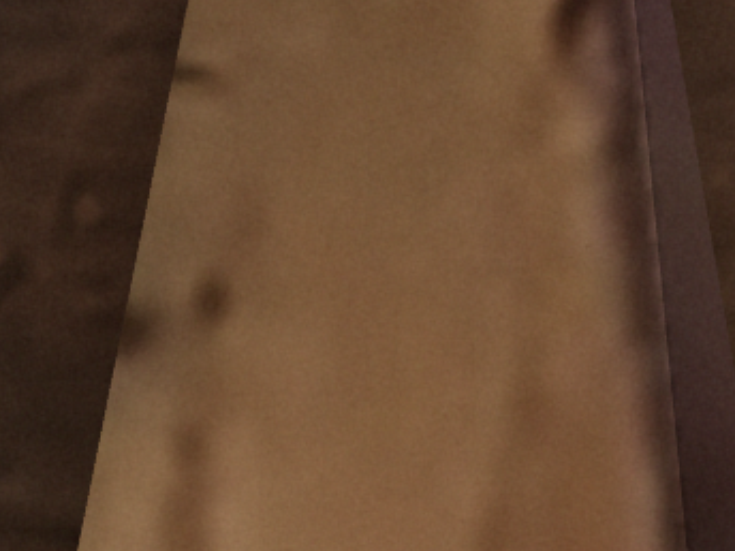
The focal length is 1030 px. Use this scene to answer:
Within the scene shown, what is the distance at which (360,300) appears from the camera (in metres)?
0.08

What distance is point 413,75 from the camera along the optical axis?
0.293 feet

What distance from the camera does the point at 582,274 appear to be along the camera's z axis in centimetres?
8.4

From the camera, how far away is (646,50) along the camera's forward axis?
0.09 meters

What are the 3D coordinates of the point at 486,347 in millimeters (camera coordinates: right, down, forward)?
(10, 6, 83)

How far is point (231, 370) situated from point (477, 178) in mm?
26

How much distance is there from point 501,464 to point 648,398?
13 mm

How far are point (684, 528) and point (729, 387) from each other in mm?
15

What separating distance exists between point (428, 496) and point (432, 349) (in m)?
0.01

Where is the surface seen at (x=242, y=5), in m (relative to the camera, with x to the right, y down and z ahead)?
(-0.011, -0.024, 0.092)

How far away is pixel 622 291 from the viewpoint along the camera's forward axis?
0.273ft

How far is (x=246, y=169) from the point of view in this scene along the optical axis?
0.09m

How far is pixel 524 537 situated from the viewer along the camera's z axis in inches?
3.10

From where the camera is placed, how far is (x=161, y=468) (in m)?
0.08

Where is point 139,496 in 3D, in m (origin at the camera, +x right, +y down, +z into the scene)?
(-0.018, 0.018, 0.081)

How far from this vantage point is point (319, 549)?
7.9cm
